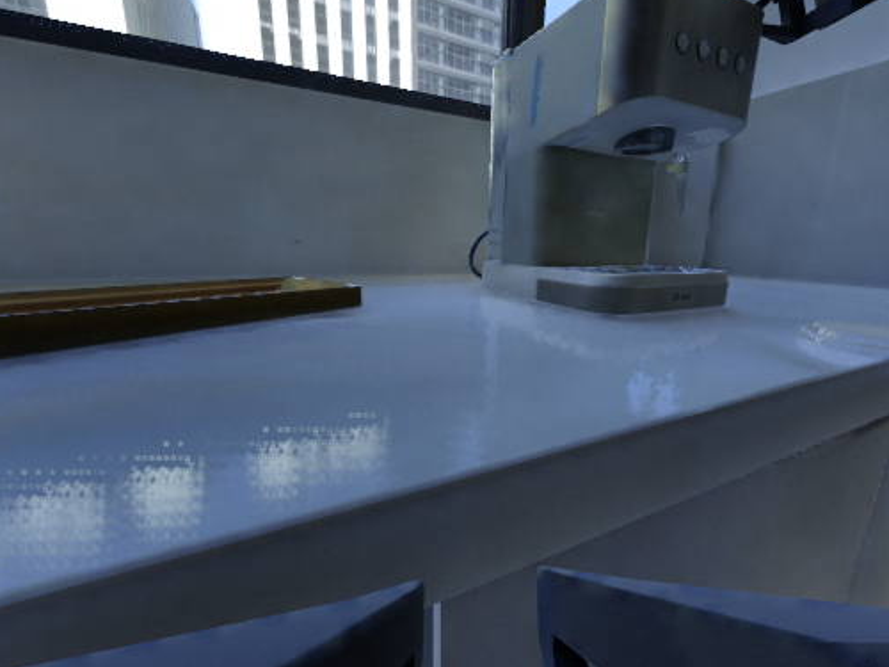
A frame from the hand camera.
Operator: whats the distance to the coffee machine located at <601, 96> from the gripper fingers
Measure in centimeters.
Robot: 38.4 centimeters
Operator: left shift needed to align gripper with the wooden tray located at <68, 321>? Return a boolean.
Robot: True
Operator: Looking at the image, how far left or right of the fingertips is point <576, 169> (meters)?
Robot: Right 0.120 meters
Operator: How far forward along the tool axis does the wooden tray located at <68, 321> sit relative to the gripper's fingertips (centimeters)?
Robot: 13.7 centimeters
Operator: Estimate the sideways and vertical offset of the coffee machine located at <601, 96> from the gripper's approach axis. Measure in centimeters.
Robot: Right 11.5 centimeters; up 29.3 centimeters
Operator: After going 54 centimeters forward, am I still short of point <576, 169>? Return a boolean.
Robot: False
